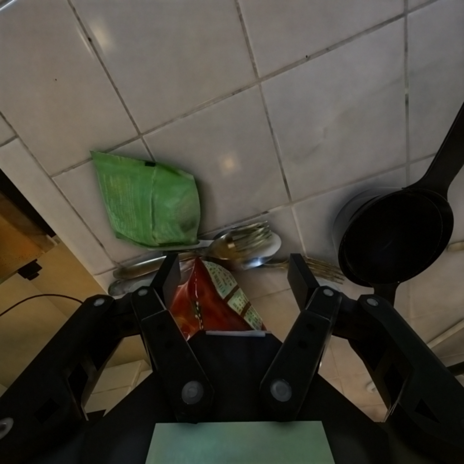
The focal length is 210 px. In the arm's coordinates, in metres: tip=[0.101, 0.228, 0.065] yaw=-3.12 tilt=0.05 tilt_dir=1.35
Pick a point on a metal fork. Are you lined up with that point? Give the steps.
Metal fork: at (219, 250)
Where the gripper would land: (234, 230)
Error right in the image: about -0.014 m
Error up in the image: about -0.020 m
Image right, in the arm's axes = (cos(yaw), sin(yaw)) = (cos(-3.12), sin(-3.12)) = (-1.000, -0.022)
Image up, in the arm's axes = (-sin(yaw), cos(yaw)) = (0.022, -1.000)
Move = error right * image right + error up * image up = -0.014 * (-1.000, -0.022) + (-0.020) * (0.022, -1.000) = (0.014, 0.020) m
Target = tip + move = (0.101, 0.228) + (0.014, 0.020) = (0.115, 0.248) m
Length of the move = sqrt(0.014^2 + 0.020^2) = 0.024 m
Lined up (within 0.02 m)? 0.024 >= 0.02, so no
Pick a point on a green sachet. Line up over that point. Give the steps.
Green sachet: at (167, 202)
Where the gripper would land: (234, 230)
Error right in the image: about -0.061 m
Error up in the image: about 0.025 m
Image right, in the arm's axes = (cos(yaw), sin(yaw)) = (cos(-3.12), sin(-3.12)) = (-1.000, -0.022)
Image up, in the arm's axes = (-sin(yaw), cos(yaw)) = (0.022, -1.000)
Move = error right * image right + error up * image up = -0.061 * (-1.000, -0.022) + 0.025 * (0.022, -1.000) = (0.062, -0.024) m
Target = tip + move = (0.101, 0.228) + (0.062, -0.024) = (0.163, 0.204) m
Length of the move = sqrt(0.062^2 + (-0.024)^2) = 0.066 m
Already lined up (within 0.02 m)? 0.066 >= 0.02, so no
